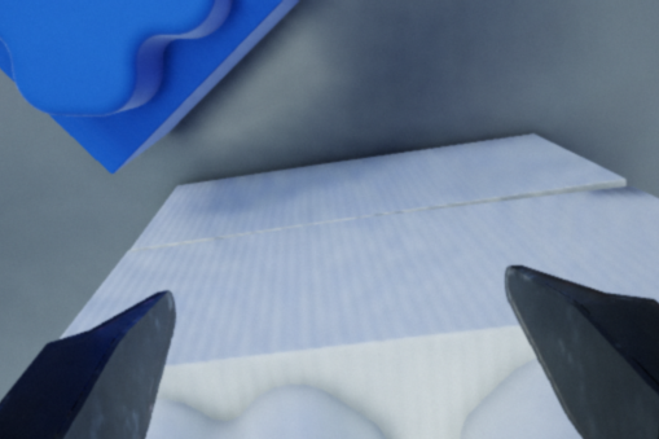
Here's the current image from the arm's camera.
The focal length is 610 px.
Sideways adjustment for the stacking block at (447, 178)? 9.0 cm to the right to line up with the stacking block at (447, 178).
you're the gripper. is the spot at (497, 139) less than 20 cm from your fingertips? No
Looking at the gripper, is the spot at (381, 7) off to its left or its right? Right, that's it.
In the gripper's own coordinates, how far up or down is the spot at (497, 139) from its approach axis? The TCP, moving up or down in the end effector's frame to center on the spot at (497, 139), needs to go 3.5 cm down.
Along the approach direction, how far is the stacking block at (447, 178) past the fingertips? 27.9 cm or so.
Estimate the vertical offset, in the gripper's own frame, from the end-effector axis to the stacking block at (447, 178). The up/down move of the end effector in its own frame that lines it up with the stacking block at (447, 178) is 4.4 cm down.
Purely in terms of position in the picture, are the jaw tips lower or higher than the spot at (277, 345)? The jaw tips are higher in the picture.
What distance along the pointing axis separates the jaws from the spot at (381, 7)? I'd say 37.3 cm.
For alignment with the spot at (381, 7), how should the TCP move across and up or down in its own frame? The sideways and vertical offset from the gripper's axis to the spot at (381, 7) is 5.0 cm to the right and 6.4 cm up.
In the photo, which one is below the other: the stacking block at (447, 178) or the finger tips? In the photo, the finger tips are below the stacking block at (447, 178).
